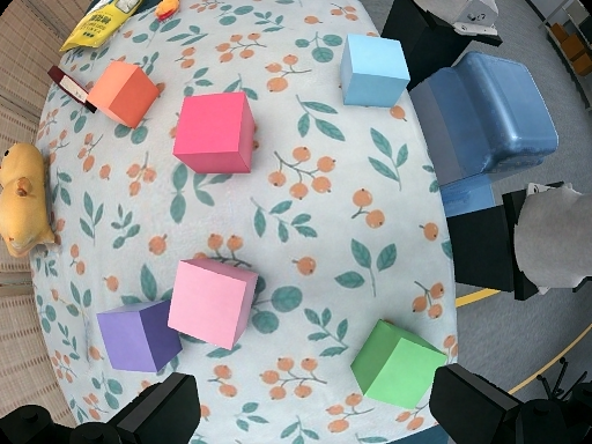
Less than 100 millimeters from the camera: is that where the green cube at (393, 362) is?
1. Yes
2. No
2.
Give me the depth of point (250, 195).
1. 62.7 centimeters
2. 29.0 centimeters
2.
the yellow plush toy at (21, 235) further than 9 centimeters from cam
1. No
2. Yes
2.
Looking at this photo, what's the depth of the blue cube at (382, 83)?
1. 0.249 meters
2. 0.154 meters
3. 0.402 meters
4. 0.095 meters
1.
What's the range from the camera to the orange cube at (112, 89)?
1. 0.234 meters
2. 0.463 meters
1.
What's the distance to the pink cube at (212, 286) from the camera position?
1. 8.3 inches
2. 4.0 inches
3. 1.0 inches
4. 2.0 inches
1.
